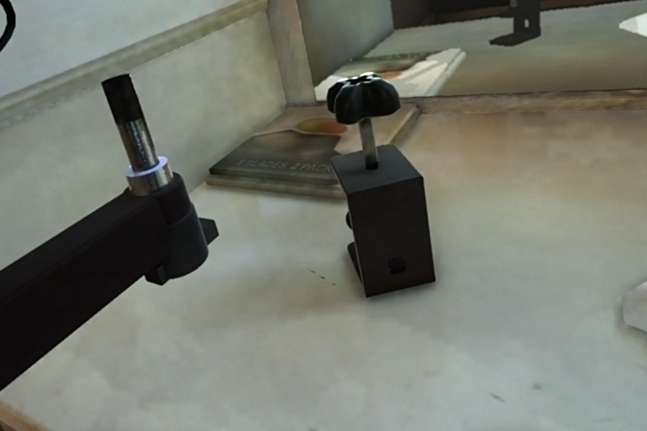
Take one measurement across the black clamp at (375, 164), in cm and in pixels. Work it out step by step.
True size: about 12.9 cm
Endpoints: (358, 76), (400, 290)
Size in the image = sqrt((400 - 358)^2 + (290 - 76)^2) = 218 px
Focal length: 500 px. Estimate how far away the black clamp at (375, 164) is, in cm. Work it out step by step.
Distance from the camera = focal length * true size / size in the image = 500 * 12.9 / 218 = 29.6 cm
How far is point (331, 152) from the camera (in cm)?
46.8
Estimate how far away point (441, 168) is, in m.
0.425
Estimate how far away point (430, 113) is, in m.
0.542
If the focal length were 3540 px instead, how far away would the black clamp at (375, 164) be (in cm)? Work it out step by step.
Distance from the camera = focal length * true size / size in the image = 3540 * 12.9 / 218 = 209.5 cm
